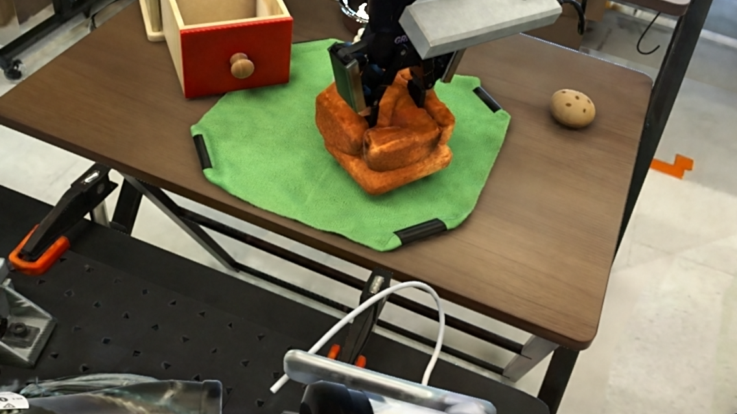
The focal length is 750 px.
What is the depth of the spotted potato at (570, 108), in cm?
86.7
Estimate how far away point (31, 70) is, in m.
1.883
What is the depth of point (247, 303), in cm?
61.9
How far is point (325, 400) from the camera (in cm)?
38.3
